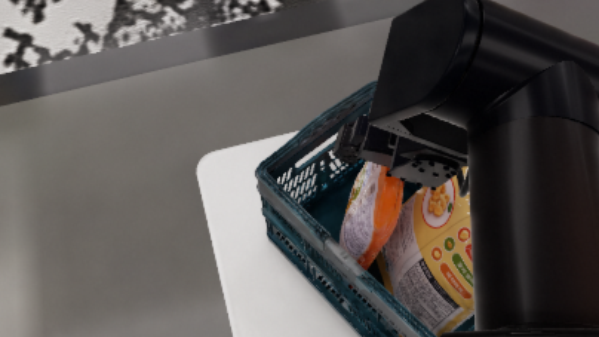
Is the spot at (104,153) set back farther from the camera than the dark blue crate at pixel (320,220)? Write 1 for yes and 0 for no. 1
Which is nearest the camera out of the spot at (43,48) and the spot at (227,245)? spot at (227,245)
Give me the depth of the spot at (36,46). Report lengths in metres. 2.22
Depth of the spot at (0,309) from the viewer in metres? 1.74
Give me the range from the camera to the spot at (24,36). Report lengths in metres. 2.24
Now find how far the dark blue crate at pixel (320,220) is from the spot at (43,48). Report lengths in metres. 1.54
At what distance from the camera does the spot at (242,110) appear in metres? 2.04
